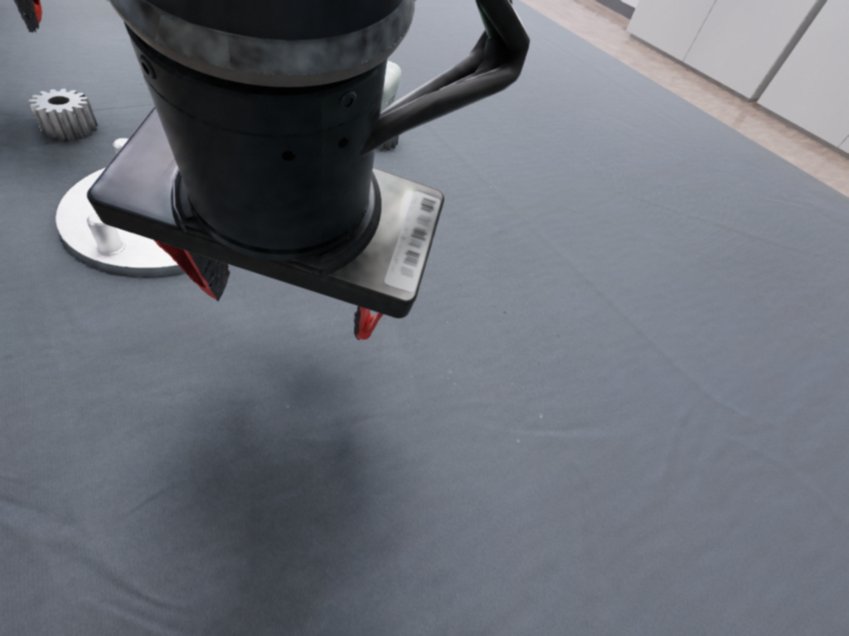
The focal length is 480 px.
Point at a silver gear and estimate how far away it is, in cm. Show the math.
Position in the image: (55, 122)
Endpoints: (54, 89), (72, 139)
Size in pixels = √((72 − 54)² + (139 − 89)²) = 53 px
Actual size ≈ 4.7 cm
Depth = focal length × actual size ÷ size in pixels = 480 × 4.7 ÷ 53 = 42.6 cm
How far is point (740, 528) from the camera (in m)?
0.279
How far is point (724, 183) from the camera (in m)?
0.562
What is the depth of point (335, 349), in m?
0.314
